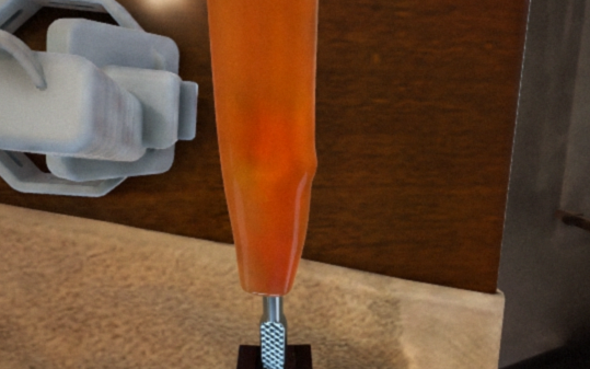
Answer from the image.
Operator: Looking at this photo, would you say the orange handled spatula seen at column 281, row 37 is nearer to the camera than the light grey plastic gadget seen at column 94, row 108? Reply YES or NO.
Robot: YES
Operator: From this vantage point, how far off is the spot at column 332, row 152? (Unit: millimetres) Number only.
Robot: 265
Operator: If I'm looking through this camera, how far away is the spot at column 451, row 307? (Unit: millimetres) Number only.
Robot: 283
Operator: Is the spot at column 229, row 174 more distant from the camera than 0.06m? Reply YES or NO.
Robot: YES
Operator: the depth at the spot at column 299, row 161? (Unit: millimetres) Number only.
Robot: 91
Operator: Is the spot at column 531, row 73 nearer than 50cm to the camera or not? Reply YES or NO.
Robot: NO
